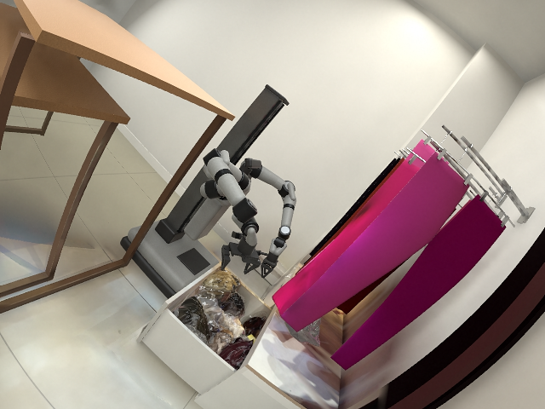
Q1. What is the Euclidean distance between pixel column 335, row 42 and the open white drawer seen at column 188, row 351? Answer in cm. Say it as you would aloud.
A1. two hundred forty-two centimetres

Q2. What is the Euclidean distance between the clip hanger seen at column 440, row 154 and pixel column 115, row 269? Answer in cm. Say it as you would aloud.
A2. one hundred sixty-one centimetres

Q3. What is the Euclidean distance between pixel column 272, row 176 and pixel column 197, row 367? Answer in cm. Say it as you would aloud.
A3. one hundred six centimetres

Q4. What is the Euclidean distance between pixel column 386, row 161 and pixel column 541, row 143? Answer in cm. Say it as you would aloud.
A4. one hundred twenty-four centimetres

